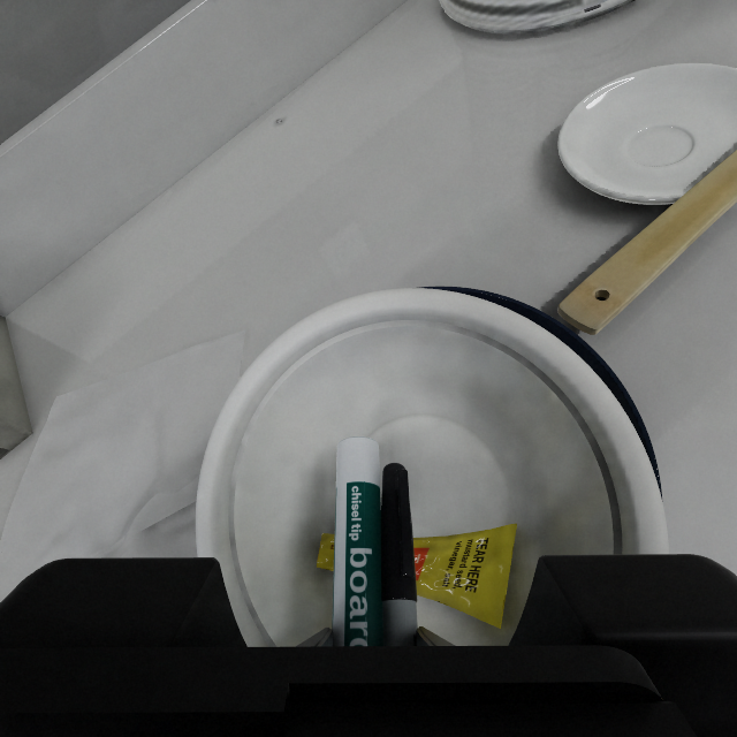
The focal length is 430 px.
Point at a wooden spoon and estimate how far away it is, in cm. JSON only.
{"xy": [651, 250], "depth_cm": 22.8}
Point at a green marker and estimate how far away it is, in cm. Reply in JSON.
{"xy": [357, 621], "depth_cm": 13.4}
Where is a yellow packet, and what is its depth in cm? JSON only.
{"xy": [464, 559], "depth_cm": 17.4}
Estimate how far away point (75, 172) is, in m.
0.40
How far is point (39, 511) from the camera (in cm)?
30.9
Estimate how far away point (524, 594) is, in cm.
16.4
